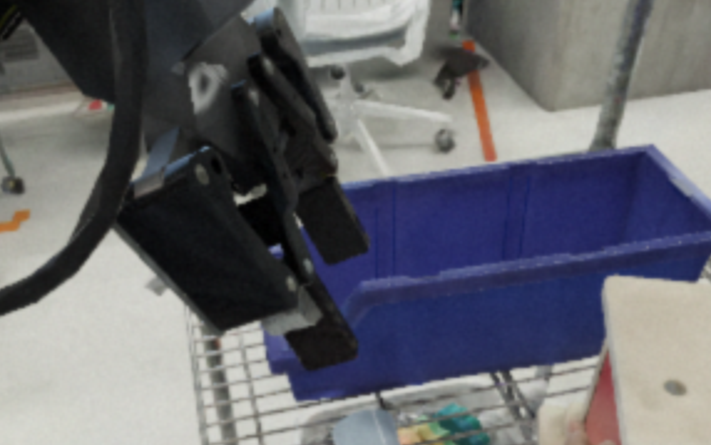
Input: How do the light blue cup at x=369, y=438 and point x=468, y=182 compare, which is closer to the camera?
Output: the light blue cup at x=369, y=438
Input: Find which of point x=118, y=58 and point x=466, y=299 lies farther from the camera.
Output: point x=466, y=299
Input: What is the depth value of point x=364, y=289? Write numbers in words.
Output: four hundred ninety-five millimetres
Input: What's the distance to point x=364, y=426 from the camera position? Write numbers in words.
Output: five hundred seven millimetres
